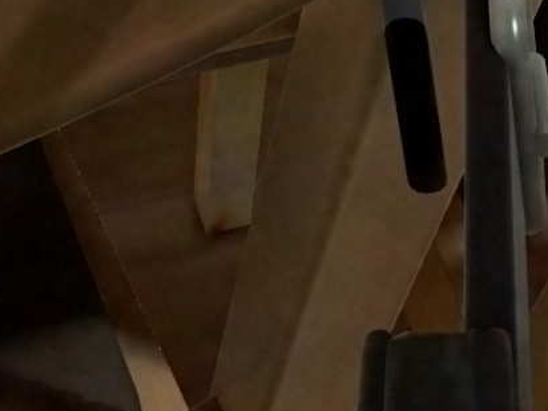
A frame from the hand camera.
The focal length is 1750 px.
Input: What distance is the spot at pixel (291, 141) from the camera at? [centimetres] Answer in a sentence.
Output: The distance from the camera to the spot at pixel (291, 141) comes out to 39.1 cm.
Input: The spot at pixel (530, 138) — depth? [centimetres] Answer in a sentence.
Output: Looking through the camera, the spot at pixel (530, 138) is about 10.6 cm away.
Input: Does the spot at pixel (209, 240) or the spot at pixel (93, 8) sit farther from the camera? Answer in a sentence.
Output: Comparing the spot at pixel (209, 240) with the spot at pixel (93, 8), the object at greater depth is the spot at pixel (209, 240).
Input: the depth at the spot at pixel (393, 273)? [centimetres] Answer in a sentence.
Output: In this image, the depth of the spot at pixel (393, 273) is roughly 42.4 cm.
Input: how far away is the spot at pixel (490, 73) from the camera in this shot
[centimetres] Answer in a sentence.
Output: From the viewpoint of this photo, the spot at pixel (490, 73) is 10.1 cm away.
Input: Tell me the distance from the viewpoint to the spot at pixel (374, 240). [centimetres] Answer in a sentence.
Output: The camera is separated from the spot at pixel (374, 240) by 40.1 cm.
